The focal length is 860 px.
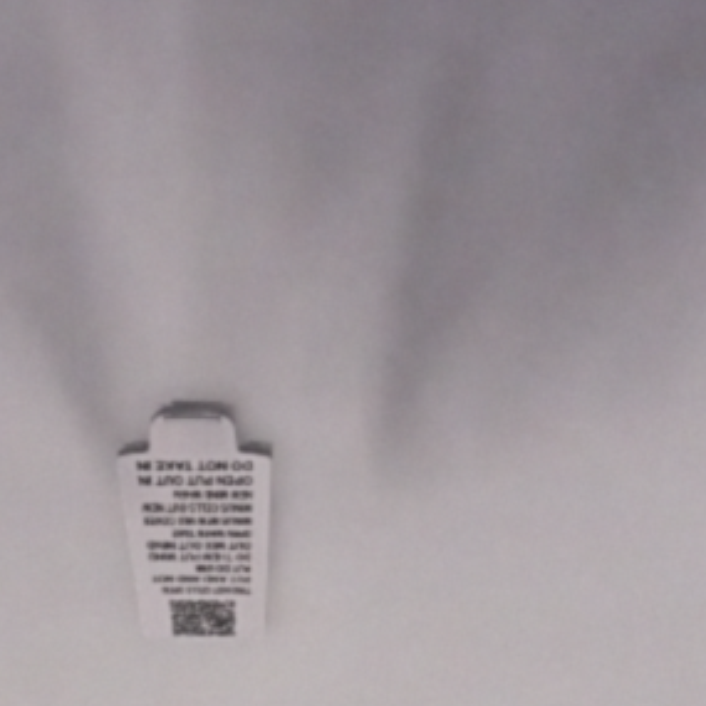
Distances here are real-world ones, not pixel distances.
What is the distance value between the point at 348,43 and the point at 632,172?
1.46 inches

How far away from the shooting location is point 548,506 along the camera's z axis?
0.481ft

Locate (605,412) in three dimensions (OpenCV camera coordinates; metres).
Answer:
(0.036, 0.009, 0.132)

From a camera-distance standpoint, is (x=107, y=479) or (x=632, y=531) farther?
(x=632, y=531)

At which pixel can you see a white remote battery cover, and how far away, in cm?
(219,514), 13.8 cm

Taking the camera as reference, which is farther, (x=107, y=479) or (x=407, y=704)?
(x=407, y=704)

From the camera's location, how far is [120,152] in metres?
0.095

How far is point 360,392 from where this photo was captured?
125 mm

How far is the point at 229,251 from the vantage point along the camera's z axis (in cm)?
10.6

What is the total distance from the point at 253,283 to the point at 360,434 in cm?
3.3

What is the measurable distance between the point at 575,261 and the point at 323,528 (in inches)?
2.45

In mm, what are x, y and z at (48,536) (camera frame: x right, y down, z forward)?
(-52, 32, 141)

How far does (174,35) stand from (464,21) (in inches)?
1.16

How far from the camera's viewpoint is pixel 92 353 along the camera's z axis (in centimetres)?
11.5

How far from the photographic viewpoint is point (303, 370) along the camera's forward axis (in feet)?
0.396

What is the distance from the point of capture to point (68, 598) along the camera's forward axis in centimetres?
15.4

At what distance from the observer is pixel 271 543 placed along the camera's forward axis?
148 mm
